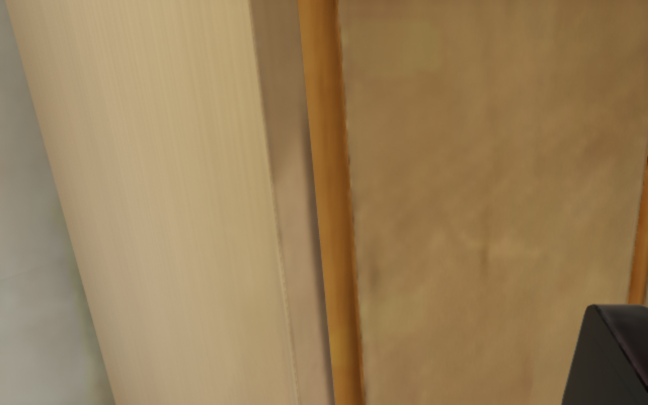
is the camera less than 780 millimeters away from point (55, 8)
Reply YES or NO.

YES

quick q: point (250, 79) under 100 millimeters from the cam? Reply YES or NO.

NO

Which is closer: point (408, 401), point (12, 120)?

point (408, 401)

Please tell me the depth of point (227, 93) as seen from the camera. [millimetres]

229

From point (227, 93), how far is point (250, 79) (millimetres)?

22

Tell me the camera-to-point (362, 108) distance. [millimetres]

242

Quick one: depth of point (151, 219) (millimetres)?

370

